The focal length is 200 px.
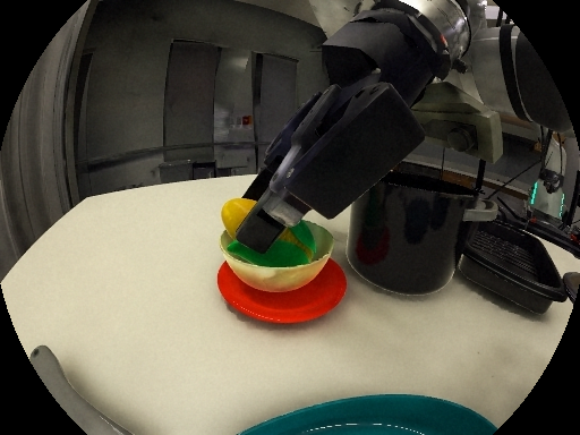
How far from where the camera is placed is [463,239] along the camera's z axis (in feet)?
0.359

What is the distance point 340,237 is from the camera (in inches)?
9.27

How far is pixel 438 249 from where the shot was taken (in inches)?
4.30

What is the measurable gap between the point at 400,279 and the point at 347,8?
21.1cm

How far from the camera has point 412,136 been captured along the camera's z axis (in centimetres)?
6.3

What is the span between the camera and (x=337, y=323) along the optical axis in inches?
4.50

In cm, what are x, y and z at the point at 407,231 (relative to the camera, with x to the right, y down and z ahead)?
(7.4, 0.9, 11.5)

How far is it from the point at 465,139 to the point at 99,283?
0.309 m

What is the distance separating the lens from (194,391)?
64 mm

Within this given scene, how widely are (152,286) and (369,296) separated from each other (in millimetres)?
169

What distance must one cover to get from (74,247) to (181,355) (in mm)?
231

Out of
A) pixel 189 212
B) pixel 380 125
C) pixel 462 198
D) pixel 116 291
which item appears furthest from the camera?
pixel 189 212

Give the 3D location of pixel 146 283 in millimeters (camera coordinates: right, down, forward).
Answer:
(-116, 54, 132)

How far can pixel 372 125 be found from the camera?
0.204 feet

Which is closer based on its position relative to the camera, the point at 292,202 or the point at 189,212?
the point at 292,202

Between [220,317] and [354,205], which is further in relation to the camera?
[354,205]

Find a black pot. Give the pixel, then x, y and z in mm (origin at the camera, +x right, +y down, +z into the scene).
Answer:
(416, 240), at (81, 15, 113)

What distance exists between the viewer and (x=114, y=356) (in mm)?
66
